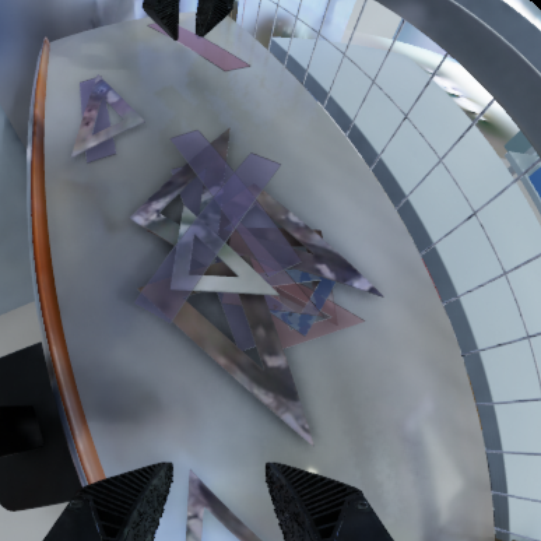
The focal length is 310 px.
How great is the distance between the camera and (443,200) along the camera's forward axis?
0.313 m

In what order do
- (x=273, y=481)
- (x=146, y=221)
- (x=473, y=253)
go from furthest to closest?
(x=473, y=253) → (x=146, y=221) → (x=273, y=481)

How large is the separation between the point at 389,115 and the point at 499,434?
0.385m

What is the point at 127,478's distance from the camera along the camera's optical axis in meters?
0.094

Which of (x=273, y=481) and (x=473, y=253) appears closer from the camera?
(x=273, y=481)

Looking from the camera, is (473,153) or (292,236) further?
(473,153)

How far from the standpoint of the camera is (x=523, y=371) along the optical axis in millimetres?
255

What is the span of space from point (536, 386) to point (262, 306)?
341mm

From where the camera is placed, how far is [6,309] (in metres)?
1.092

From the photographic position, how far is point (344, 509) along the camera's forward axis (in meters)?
0.080

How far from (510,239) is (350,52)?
37.3 centimetres

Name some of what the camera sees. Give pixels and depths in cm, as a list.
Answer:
- pink triangle ruler (343, 322): 21.8 cm
- purple straight ruler (165, 281): 18.7 cm

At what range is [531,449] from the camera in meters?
0.222

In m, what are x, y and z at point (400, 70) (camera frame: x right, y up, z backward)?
(0.241, 0.361, -0.448)

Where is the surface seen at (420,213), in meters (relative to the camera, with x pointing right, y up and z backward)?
(0.153, 0.063, -0.292)

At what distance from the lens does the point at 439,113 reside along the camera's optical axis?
40.9 centimetres

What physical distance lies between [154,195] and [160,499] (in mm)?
206

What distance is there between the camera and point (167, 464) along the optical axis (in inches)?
4.36
